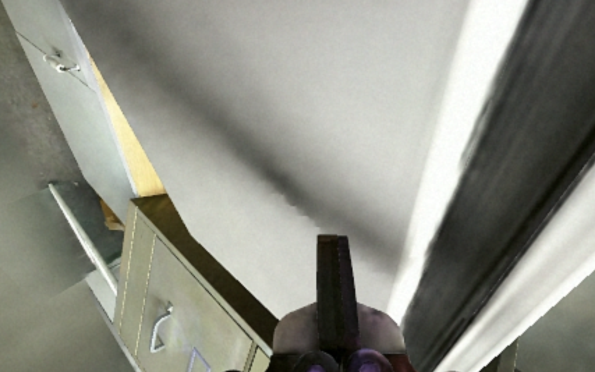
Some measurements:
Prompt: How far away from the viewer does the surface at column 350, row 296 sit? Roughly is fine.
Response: Roughly 9 cm.

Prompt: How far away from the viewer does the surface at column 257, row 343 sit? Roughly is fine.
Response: Roughly 49 cm.

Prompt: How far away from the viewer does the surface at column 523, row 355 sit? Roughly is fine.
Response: Roughly 104 cm.

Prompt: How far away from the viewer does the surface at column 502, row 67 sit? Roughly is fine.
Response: Roughly 6 cm.

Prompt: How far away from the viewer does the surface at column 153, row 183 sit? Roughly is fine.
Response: Roughly 74 cm.

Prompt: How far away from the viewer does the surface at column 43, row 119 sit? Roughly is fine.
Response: Roughly 128 cm.

